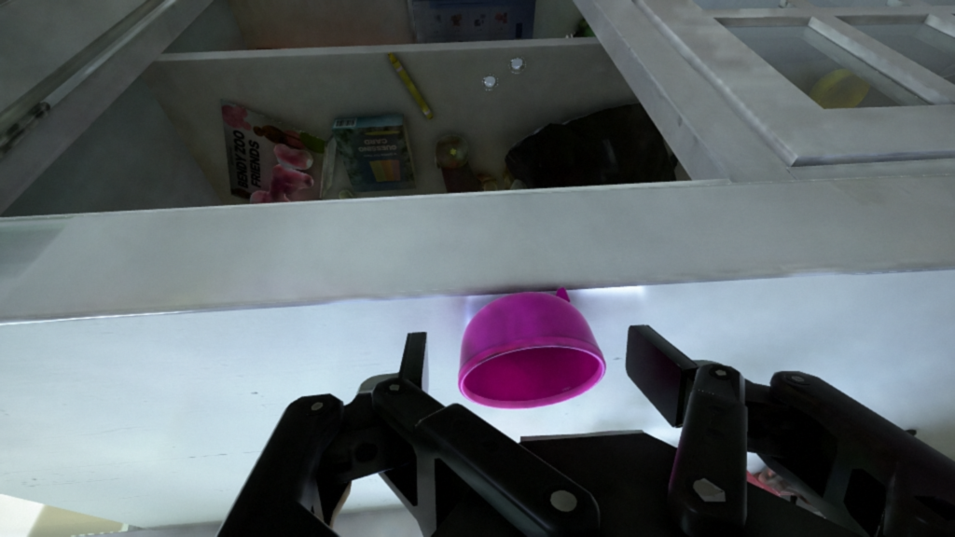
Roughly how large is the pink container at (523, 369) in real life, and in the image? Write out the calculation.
Real size ≈ 5.2 cm
Edges: (460, 359), (595, 340)
Size in pixels = √((595 − 460)² + (359 − 340)²) = 136 px
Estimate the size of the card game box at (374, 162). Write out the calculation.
Real size ≈ 10.3 cm
Edges: (371, 115), (376, 191)
Size in pixels = √((376 − 371)² + (191 − 115)²) = 76 px
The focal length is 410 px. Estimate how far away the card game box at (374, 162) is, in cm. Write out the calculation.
Distance from the camera = focal length × real size ÷ size in pixels = 410 × 10.3 ÷ 76 = 55.6 cm
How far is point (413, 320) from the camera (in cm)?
18.4
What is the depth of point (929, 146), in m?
0.28
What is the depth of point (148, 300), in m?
0.17
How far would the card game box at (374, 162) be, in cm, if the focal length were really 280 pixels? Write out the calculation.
Distance from the camera = focal length × real size ÷ size in pixels = 280 × 10.3 ÷ 76 = 37.9 cm
